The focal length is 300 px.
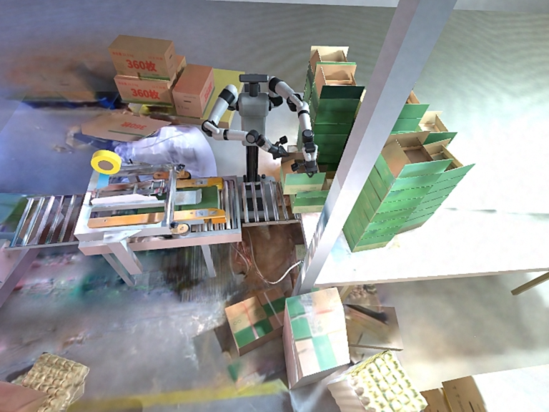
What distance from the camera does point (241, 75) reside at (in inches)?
70.87

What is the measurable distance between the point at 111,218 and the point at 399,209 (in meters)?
1.714

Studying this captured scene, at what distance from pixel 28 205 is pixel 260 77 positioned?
1.775 m

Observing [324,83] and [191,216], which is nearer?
[324,83]

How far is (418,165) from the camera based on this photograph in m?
1.274

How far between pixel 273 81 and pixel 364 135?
3.964 feet

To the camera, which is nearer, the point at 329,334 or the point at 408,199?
the point at 408,199

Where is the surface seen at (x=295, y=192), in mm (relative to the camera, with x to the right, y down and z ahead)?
(131, -82, 1847)

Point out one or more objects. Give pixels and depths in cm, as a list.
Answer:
- green cardboard box (361, 212): 169.3 cm
- box taping machine (129, 224): 186.5 cm

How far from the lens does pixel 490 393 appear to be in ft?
5.267

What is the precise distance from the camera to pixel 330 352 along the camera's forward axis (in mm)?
1540

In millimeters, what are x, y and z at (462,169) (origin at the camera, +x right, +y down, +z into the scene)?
(980, -189, 1558)

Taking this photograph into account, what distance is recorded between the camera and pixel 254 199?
7.033ft

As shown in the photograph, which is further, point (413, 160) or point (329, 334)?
point (329, 334)

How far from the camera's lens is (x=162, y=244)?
195.1 centimetres

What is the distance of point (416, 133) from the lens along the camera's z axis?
1.392 meters

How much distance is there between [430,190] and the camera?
1623 millimetres

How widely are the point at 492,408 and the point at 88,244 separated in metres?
2.461
